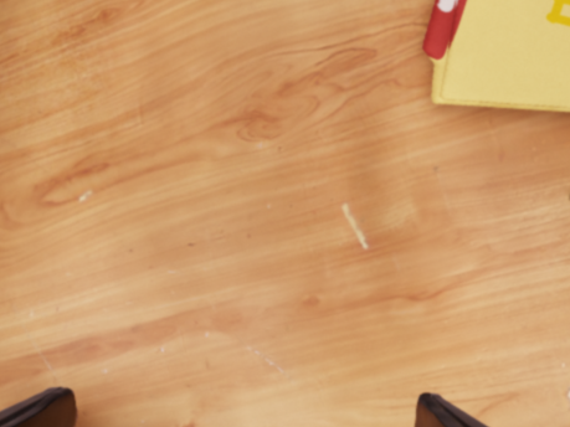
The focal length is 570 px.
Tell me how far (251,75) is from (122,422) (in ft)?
0.705

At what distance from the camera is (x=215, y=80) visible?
1.028 ft

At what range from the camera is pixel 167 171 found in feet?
1.057

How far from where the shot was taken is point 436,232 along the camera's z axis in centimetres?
29.1

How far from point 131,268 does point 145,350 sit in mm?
49

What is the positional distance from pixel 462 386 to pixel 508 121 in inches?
5.44

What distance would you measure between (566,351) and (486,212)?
8.2 cm

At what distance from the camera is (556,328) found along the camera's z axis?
279 mm

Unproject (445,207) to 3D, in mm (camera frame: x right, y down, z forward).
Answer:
(82, -2, 289)

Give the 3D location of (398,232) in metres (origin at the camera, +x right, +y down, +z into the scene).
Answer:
(0.059, 0.011, 0.295)

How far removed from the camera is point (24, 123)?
0.340 metres

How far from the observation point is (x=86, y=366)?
1.113 ft

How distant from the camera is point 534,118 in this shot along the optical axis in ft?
0.912

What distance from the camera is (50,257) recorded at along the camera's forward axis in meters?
0.341

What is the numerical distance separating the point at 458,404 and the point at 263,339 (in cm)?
11.1

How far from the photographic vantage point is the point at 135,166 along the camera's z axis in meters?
0.326

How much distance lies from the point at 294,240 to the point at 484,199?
100mm

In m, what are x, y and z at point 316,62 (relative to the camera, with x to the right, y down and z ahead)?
(0.017, -0.077, 0.301)
